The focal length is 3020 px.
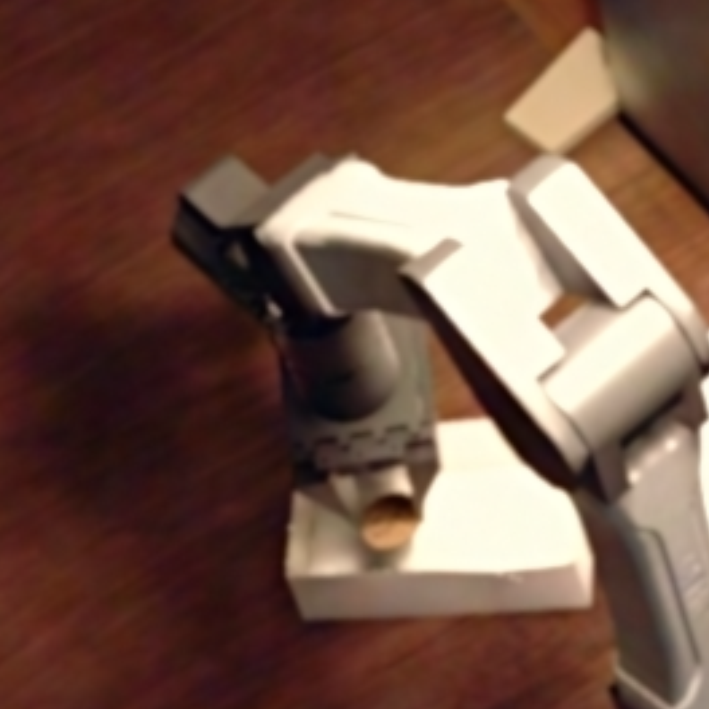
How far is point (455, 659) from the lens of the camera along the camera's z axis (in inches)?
68.37

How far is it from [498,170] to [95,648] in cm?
41.7

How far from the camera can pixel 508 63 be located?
2009 millimetres

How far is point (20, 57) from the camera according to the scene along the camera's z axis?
209.6cm

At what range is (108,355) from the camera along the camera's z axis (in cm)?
192.2

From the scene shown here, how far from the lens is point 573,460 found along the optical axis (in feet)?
4.346

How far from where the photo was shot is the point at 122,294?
195.1cm

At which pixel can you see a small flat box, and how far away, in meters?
(570,87), 1.972 meters

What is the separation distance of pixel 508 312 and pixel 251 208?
26.0 cm

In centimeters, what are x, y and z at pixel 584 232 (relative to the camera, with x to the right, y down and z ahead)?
(10.2, -5.4, 134.5)

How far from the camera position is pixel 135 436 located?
73.97 inches

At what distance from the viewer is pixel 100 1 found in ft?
6.938

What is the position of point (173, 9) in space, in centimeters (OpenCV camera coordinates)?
(-12.4, -23.7, 209.7)
